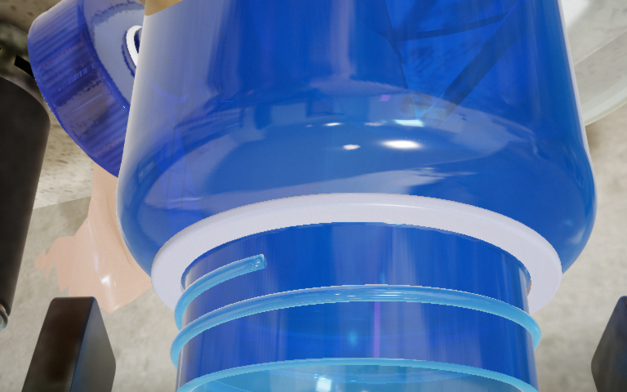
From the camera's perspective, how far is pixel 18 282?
2.152 feet

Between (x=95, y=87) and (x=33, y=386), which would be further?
(x=95, y=87)

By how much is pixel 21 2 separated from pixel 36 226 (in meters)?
0.28

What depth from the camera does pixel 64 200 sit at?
67.4 centimetres

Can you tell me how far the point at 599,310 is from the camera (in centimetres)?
44.2

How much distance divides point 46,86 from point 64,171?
42.3 cm

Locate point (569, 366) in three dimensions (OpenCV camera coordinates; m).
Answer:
(0.150, 0.100, 0.436)

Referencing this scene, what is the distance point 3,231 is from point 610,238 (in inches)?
14.14

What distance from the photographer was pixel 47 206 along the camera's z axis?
68.3cm

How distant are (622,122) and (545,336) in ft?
0.50

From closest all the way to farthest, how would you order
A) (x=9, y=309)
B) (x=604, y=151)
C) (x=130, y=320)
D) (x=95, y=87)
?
(x=95, y=87) < (x=9, y=309) < (x=604, y=151) < (x=130, y=320)

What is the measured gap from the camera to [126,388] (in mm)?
559

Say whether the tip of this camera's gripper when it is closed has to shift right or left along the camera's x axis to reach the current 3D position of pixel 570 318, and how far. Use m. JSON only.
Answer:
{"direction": "right", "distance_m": 0.147}

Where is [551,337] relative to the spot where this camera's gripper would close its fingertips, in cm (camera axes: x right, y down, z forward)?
(13.6, 7.2, 31.0)

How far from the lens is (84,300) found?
11.9 cm

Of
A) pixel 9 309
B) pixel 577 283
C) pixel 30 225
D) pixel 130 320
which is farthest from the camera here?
pixel 30 225

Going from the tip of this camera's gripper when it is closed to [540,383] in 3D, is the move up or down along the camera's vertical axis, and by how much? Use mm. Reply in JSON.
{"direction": "down", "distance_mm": 97}

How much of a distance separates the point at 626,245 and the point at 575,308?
0.05m

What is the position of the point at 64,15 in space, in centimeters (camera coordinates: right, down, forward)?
(-7.6, -5.5, 22.7)

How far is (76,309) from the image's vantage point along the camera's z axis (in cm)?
11.8

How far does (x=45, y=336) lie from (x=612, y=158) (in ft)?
1.43

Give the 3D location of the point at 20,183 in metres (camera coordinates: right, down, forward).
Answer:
(-0.172, -0.007, 0.437)

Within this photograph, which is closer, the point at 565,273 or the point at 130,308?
the point at 565,273

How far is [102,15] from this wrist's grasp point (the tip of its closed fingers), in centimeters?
14.1

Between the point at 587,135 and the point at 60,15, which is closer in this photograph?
the point at 60,15

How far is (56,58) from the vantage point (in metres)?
0.22

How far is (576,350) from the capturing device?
438 millimetres
